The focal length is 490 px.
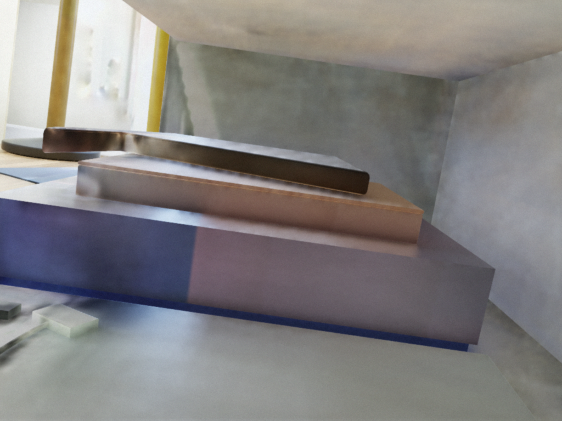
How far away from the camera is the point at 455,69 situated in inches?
17.01

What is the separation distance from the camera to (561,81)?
0.989 ft

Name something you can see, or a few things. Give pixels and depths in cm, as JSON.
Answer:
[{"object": "flat dark slab", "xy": [296, 161], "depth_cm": 30.1}]

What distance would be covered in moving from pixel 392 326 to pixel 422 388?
5.5cm

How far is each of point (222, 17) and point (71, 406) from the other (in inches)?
11.14

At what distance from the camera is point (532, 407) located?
208mm

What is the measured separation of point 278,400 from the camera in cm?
17.3

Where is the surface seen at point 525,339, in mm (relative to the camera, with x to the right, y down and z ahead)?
(143, 76, 286)

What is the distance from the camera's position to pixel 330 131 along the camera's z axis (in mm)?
509

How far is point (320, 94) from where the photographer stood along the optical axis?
50.3cm

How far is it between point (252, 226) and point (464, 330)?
0.121 meters

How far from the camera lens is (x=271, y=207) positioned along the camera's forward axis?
275 millimetres

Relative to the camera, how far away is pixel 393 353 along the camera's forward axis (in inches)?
8.87

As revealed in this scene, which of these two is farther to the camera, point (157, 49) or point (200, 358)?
point (157, 49)

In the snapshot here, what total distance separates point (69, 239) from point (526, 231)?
0.902 ft

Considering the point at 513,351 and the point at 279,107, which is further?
the point at 279,107

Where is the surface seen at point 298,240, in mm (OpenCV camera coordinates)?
(9, 15, 245)

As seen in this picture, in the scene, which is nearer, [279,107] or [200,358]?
[200,358]
